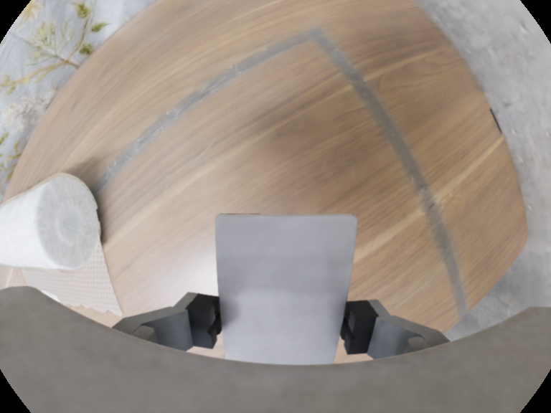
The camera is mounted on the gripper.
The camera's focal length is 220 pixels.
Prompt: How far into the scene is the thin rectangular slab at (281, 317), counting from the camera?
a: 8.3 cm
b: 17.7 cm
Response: a

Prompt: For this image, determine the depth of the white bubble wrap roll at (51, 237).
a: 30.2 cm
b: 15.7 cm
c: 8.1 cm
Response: b

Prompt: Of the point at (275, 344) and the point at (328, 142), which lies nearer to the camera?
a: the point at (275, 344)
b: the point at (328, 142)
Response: a

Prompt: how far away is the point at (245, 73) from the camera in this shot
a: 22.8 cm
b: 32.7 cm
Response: a

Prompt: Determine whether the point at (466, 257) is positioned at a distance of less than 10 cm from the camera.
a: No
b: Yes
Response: a

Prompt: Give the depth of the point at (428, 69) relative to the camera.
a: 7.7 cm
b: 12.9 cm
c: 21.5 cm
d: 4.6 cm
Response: c

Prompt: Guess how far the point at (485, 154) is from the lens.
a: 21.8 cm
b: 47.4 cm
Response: a

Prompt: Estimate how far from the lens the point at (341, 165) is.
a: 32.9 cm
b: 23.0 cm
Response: b

